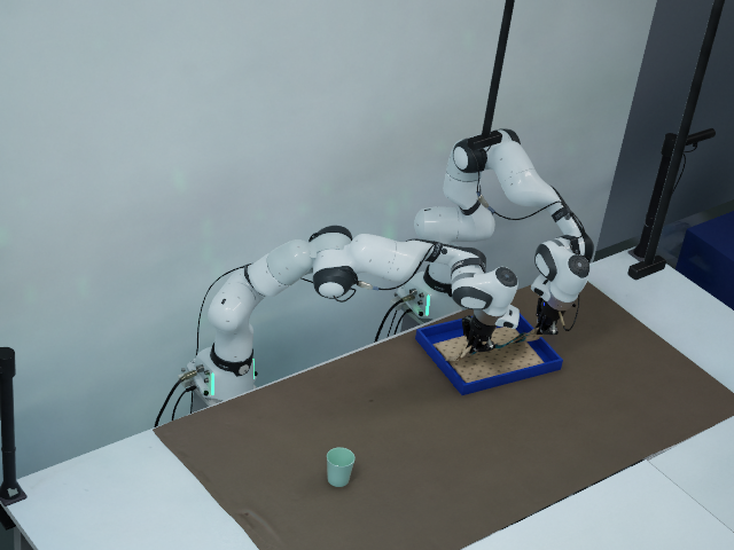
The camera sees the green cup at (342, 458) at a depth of 13.3 ft.
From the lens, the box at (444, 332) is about 15.2 ft away.
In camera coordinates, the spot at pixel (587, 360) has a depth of 15.1 ft.
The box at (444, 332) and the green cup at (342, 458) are 2.4 ft apart.
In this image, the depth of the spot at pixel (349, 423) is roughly 13.9 ft.
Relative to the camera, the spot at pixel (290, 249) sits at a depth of 13.3 ft.
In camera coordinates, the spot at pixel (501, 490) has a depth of 13.4 ft.
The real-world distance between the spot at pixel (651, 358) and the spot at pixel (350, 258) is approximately 3.8 ft.
